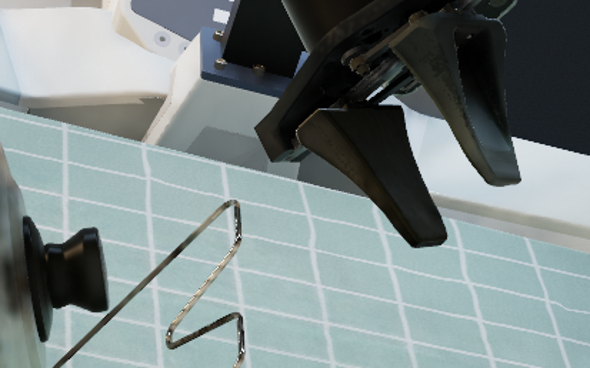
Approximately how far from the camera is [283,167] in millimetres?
1644

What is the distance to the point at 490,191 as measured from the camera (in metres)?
1.68

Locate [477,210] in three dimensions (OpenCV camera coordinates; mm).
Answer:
(118, 17, 1671)

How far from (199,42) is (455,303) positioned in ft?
0.91

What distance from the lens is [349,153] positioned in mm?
1098

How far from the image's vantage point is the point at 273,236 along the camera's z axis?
4.796 feet

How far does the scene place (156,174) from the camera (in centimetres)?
148.4

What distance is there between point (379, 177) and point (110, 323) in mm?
279

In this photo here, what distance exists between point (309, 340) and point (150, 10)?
1.310 feet

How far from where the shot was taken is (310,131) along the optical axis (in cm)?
110.4

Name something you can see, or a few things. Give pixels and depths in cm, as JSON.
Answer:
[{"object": "silver pot lid", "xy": [7, 287], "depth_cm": 104.4}]

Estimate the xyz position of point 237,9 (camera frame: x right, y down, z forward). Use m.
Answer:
(-0.035, -0.107, 1.589)

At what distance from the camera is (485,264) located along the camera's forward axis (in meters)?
1.51

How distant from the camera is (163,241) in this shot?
1.42 m
